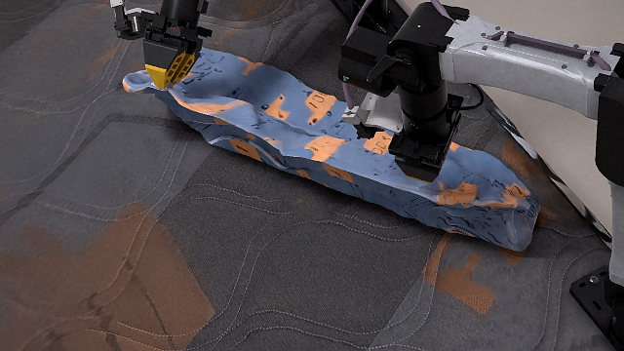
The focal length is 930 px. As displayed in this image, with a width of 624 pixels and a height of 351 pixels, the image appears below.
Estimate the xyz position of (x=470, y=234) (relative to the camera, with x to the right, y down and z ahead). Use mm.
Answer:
(225, 84, 1328)

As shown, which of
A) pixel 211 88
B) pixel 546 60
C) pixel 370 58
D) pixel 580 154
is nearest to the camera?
pixel 546 60

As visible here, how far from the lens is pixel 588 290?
49.99 inches

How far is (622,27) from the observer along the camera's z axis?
7.583 feet

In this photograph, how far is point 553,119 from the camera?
7.055ft

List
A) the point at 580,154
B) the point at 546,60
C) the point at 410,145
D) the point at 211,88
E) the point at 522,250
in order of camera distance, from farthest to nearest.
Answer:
the point at 580,154 → the point at 211,88 → the point at 522,250 → the point at 410,145 → the point at 546,60

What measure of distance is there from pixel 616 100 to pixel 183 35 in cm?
64.1

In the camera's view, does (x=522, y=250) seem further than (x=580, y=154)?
No

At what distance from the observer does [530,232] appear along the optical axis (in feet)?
4.18

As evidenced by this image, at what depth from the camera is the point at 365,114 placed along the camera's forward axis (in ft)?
3.87

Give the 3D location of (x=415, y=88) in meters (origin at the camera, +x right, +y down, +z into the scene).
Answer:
(0.115, -0.097, 1.038)

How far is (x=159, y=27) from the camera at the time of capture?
4.262ft

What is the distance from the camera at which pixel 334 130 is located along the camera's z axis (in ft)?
4.85

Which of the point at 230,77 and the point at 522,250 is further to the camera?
the point at 230,77

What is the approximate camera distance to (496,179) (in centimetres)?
138.7

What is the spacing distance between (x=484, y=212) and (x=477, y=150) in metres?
0.18

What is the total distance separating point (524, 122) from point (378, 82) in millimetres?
1138

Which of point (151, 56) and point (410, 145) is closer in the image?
point (410, 145)

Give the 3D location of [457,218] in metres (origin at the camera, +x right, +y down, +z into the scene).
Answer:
(0.204, 0.061, 1.307)

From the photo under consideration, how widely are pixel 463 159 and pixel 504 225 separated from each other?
17.9 centimetres

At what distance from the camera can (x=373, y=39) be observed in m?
1.09

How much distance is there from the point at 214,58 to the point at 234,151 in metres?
0.21

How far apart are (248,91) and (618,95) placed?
30.04 inches
